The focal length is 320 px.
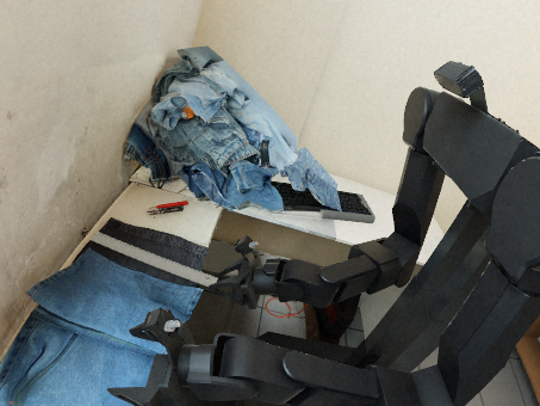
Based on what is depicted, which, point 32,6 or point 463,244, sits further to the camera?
point 463,244

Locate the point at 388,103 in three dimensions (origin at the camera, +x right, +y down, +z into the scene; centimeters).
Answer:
(46.9, -41.0, 118.3)

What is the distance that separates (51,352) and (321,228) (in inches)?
31.19

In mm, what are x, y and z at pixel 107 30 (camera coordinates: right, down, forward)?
(-328, -359, 529)

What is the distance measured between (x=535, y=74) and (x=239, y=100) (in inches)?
51.39

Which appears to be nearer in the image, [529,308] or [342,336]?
[529,308]

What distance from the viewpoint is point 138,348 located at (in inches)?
18.67

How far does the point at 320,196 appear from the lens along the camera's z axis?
1.011m

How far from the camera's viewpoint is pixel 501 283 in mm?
283

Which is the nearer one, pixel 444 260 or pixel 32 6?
pixel 32 6

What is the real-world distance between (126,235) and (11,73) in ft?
1.541

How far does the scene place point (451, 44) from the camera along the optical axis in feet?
3.351

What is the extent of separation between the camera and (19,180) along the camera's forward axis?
1.349 feet

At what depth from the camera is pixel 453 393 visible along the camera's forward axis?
0.346 metres

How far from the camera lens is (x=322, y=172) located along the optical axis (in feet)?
3.261

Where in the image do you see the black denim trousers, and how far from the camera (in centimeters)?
(160, 244), 71.7 centimeters

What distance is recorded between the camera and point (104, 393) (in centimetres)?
38.1

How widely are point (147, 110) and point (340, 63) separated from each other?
2.380 feet

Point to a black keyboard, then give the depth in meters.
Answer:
(364, 214), 1.071 meters
